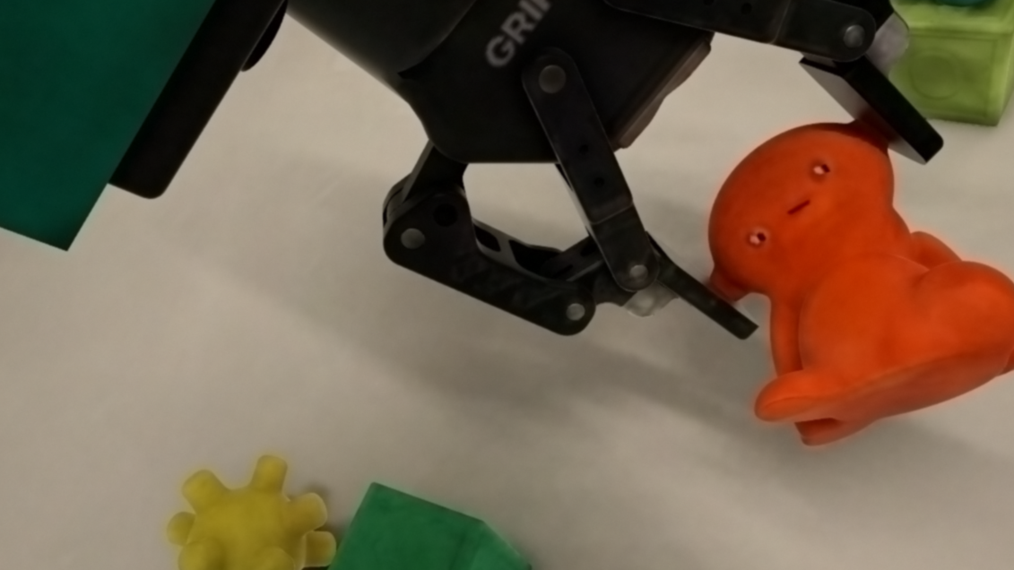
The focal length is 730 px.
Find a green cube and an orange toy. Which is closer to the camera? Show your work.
Green cube: at (413, 567), depth ≈ 26.1 cm
Orange toy: at (932, 315), depth ≈ 15.6 cm
Comparison: 15.6 < 26.1
Closer: orange toy
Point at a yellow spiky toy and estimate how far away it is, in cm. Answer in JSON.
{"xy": [233, 535], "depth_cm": 30.0}
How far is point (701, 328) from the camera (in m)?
0.336
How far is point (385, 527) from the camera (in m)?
0.275
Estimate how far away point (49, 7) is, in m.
0.067
